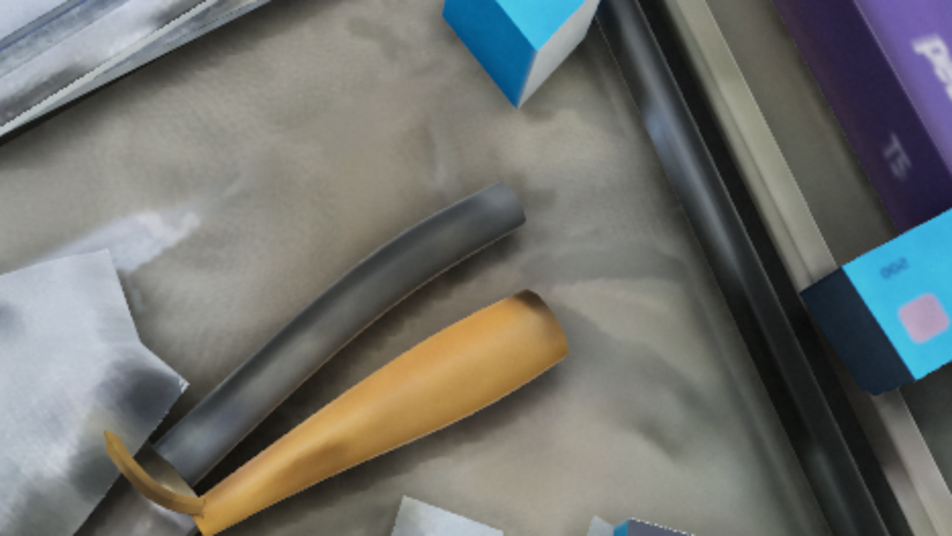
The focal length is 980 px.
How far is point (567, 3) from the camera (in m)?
0.300
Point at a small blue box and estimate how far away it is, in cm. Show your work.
Location: (908, 335)
Edges: (884, 244), (949, 360)
Span in pixels = √((949 − 884)² + (360 − 244)²) = 133 px
Real span ≈ 3.7 cm
Distance from the camera = focal length × real span ÷ span in pixels = 980 × 3.7 ÷ 133 = 27.3 cm
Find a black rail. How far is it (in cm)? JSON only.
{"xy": [720, 162], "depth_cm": 32.0}
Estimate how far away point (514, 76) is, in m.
0.312
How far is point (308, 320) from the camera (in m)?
0.279
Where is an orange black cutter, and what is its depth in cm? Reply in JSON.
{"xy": [478, 376], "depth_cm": 27.5}
